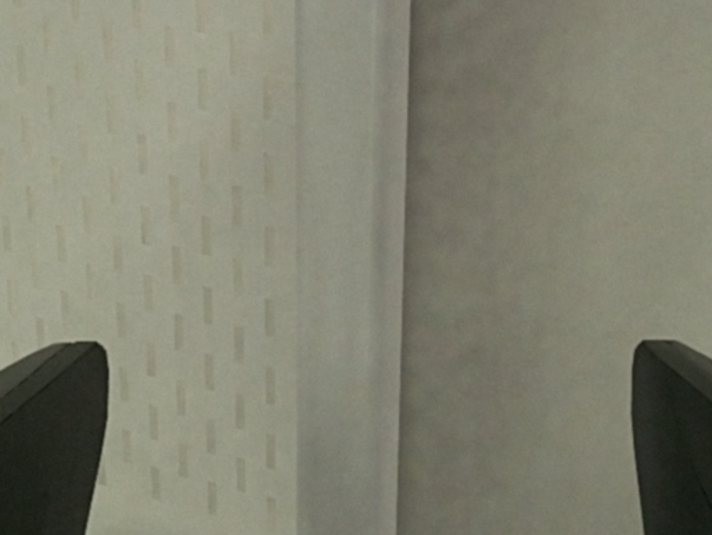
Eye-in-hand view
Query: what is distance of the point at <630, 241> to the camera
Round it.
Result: 11 in.
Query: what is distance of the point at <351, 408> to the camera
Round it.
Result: 7 in.
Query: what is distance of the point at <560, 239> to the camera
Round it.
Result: 11 in.
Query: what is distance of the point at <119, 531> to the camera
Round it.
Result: 15 in.
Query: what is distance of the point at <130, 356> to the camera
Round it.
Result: 14 in.
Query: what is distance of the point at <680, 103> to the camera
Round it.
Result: 10 in.
